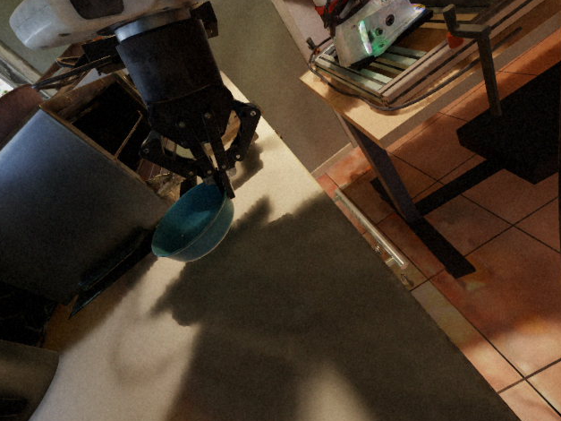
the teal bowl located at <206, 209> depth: 14.2 inches
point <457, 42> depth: 19.2 inches
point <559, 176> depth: 20.6 inches
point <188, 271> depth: 14.1 inches
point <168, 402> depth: 9.7 inches
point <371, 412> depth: 6.4 inches
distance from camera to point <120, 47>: 7.3 inches
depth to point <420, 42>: 25.6 inches
